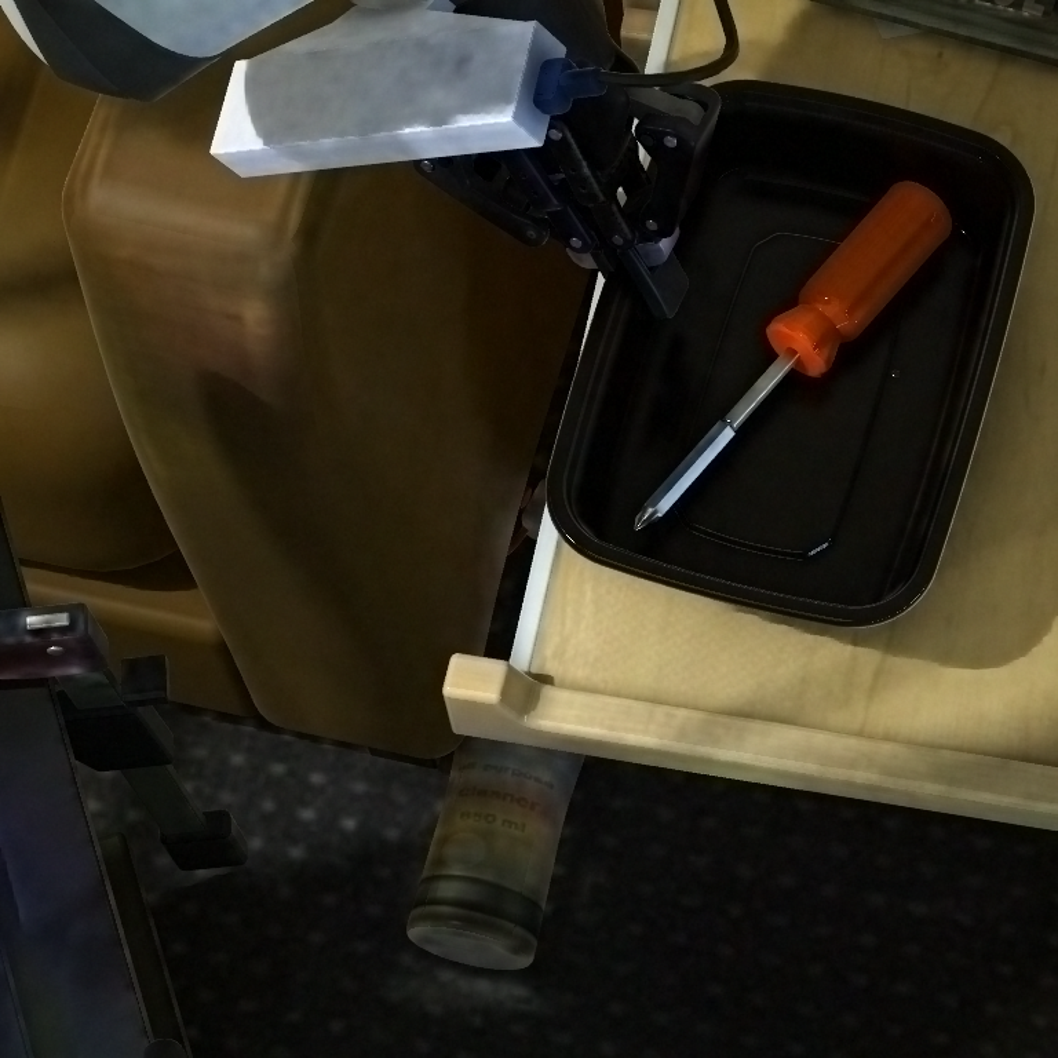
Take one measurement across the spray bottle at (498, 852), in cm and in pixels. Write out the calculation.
True size ≈ 7.4 cm
Endpoints: (434, 836), (553, 866)
Size in the image = √((553 - 434)² + (866 - 836)²) = 123 px
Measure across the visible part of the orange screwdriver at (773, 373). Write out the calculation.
True size ≈ 18.1 cm
Endpoints: (635, 528), (935, 194)
Size in the image = √((935 - 635)² + (528 - 194)²) = 449 px
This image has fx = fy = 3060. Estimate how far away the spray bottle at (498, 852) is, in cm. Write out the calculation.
Depth = focal length × true size / size in the image = 3060 × 7.4 / 123 = 184.1 cm
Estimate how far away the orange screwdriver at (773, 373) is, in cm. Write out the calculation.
Depth = focal length × true size / size in the image = 3060 × 18.1 / 449 = 123.4 cm
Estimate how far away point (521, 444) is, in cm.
180.8
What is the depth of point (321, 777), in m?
1.92
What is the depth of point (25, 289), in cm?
154.5
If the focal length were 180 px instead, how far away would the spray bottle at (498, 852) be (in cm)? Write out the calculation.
Depth = focal length × true size / size in the image = 180 × 7.4 / 123 = 10.8 cm
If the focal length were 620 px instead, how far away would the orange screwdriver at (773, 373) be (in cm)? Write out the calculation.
Depth = focal length × true size / size in the image = 620 × 18.1 / 449 = 25.0 cm
